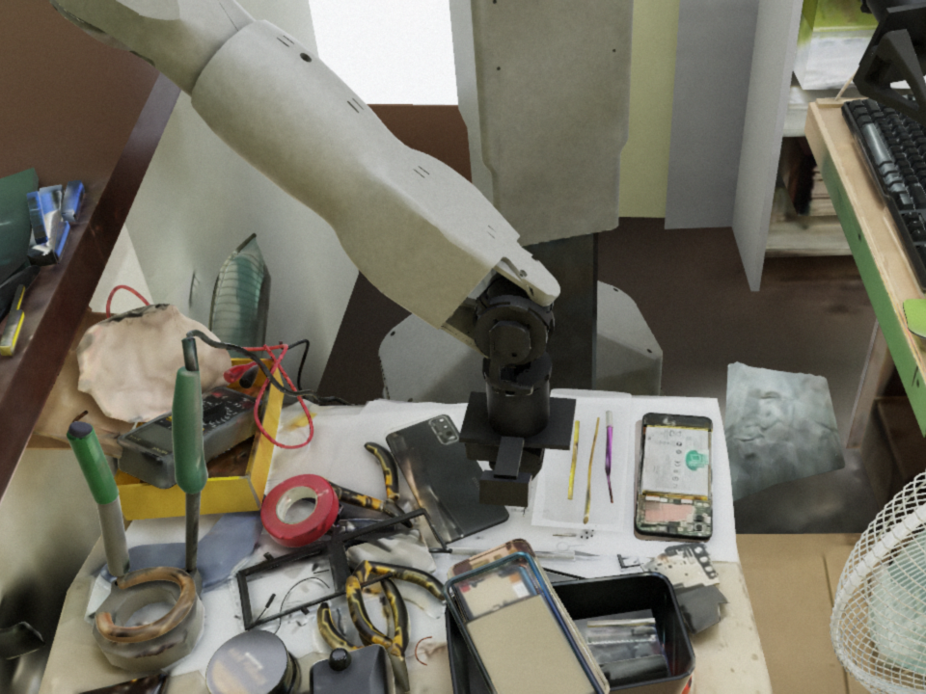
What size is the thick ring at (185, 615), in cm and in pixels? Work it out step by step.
Real size ≈ 9.1 cm
Edges: (143, 568), (152, 669)
Size in the image = √((152 − 143)² + (669 − 568)²) = 101 px
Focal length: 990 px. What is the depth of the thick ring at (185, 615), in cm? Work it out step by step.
Depth = focal length × real size / size in the image = 990 × 9.1 / 101 = 89.2 cm
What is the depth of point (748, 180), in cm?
241.1
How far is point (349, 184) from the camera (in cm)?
79.3
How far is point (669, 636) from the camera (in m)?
0.84
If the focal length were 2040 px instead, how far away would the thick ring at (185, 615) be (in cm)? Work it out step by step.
Depth = focal length × real size / size in the image = 2040 × 9.1 / 101 = 183.8 cm
